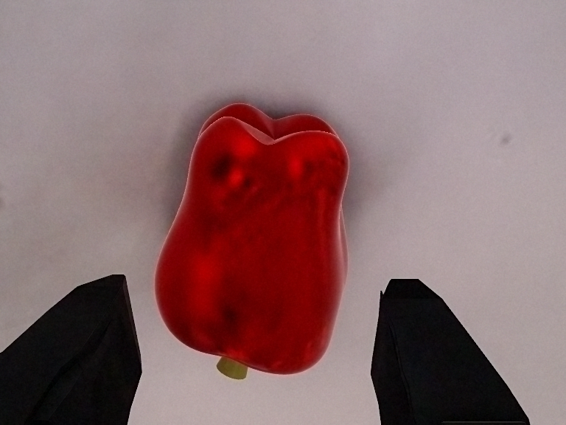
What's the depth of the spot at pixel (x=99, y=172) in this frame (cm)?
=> 14.8 centimeters or so.
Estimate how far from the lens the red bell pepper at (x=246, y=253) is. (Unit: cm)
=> Somewhere near 11.3 centimeters.
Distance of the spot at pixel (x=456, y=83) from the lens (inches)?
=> About 5.3 inches.
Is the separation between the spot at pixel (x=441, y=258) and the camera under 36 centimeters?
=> Yes.
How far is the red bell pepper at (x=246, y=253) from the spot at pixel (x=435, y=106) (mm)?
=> Close to 66 millimeters.
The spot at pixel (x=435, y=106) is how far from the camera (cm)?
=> Maybe 13.8 centimeters.
